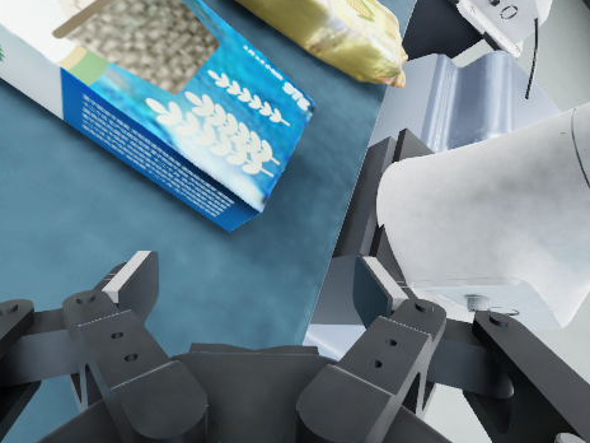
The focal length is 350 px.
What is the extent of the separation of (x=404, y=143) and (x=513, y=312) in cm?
17.7

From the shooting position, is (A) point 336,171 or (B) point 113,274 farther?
(A) point 336,171

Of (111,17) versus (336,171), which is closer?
(111,17)

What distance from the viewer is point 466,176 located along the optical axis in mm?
272

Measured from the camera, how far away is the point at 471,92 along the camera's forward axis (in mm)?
526

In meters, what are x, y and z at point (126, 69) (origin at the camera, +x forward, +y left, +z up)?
(0.162, 0.085, 0.077)

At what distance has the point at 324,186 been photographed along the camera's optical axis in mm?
293

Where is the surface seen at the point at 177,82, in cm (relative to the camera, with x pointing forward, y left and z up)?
(17.7, 6.4, 7.6)

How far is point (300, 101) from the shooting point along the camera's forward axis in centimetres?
22.8

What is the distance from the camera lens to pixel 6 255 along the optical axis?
159 mm

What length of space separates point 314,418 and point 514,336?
66 millimetres

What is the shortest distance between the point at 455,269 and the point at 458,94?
0.377m

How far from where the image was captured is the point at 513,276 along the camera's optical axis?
25.6cm

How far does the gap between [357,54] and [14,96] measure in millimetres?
269

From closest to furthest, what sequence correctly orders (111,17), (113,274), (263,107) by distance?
1. (113,274)
2. (111,17)
3. (263,107)

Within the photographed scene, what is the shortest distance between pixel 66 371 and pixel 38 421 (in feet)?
0.307

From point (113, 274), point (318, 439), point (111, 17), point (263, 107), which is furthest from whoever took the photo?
point (263, 107)

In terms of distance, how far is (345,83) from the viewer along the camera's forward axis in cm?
34.2

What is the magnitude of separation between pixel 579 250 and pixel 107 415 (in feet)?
0.884

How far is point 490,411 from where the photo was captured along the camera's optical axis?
0.100 metres

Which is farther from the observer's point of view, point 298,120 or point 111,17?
point 298,120

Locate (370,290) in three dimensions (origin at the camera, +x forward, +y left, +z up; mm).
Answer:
(132, -26, -24)

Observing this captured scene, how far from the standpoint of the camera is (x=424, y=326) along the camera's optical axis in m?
0.099
